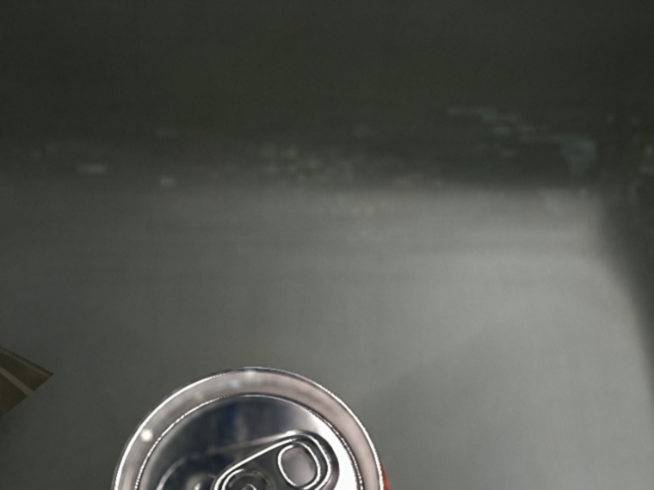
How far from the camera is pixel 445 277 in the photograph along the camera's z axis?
331 mm

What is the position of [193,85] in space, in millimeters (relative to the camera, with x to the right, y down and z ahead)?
(-44, -53, 314)

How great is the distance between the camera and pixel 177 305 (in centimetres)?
32.2

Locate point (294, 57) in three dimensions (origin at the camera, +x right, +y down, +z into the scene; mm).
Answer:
(-10, -60, 305)

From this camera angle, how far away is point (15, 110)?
0.321 m

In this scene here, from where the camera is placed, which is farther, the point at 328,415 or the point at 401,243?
the point at 401,243

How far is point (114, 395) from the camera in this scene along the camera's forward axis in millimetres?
306

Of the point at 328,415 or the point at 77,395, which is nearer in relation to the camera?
the point at 328,415

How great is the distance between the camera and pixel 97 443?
0.299 meters

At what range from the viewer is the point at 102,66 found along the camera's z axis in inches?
12.10

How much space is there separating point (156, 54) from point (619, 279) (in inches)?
6.90

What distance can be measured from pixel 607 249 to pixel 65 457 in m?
0.197

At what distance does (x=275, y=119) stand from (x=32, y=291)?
0.102 m

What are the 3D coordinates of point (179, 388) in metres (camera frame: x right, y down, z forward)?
(-0.030, 0.030, 0.196)

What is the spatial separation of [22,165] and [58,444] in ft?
0.324

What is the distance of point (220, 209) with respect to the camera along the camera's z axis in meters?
0.335

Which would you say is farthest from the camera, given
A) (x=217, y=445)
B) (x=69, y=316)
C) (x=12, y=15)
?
(x=69, y=316)

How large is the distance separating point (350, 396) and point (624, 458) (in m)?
0.088

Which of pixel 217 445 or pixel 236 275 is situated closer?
pixel 217 445

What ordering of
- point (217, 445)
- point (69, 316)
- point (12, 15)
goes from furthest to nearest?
point (69, 316) > point (12, 15) > point (217, 445)

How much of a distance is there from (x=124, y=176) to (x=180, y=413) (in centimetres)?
15.3

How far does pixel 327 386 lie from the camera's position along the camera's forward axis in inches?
12.21

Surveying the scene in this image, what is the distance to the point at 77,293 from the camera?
0.323 m
